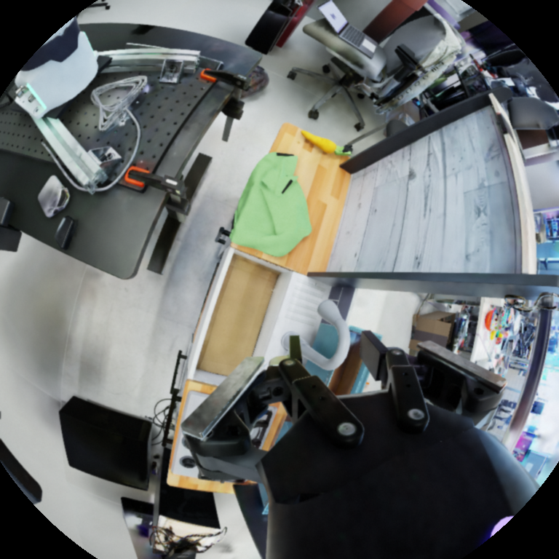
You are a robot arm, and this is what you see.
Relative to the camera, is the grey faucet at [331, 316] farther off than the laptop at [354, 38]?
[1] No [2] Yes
1
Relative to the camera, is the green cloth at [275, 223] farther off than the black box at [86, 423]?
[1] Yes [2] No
2
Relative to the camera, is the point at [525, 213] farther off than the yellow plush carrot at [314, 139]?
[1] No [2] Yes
1
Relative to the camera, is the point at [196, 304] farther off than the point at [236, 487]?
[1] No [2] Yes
2
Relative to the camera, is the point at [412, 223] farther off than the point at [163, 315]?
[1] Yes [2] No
2
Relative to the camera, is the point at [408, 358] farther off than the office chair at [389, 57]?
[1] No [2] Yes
1
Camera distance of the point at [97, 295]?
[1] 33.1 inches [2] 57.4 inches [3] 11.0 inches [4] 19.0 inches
1
